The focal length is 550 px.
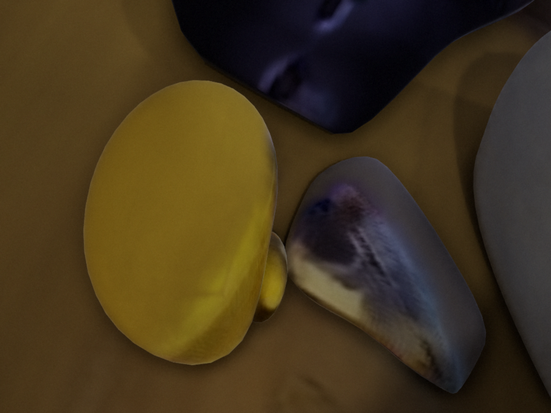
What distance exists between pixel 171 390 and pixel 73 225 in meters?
0.097

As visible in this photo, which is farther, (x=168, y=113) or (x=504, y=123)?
(x=504, y=123)

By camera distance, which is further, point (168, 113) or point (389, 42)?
point (389, 42)

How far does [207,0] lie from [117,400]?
0.707ft

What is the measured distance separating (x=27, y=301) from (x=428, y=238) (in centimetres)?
19.4

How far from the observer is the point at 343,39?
301 mm

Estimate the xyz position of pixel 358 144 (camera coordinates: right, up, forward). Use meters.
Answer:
(0.049, 0.037, 0.323)

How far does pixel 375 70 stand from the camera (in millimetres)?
305

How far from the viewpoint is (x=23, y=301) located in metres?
0.259

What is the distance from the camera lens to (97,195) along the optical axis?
236mm

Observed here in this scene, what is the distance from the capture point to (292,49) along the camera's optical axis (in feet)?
0.990

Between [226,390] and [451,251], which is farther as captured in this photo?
[451,251]

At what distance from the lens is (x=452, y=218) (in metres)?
0.309

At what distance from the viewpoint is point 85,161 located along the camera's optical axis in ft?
0.968

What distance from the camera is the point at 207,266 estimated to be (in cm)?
22.5

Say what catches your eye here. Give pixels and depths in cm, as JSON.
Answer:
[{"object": "yellow rounded toy", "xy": [195, 186], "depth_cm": 22.8}, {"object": "small grey wedge", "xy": [374, 280], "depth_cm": 25.2}]

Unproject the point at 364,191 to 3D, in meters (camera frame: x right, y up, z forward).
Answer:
(0.044, 0.007, 0.273)

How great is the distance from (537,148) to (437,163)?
93mm
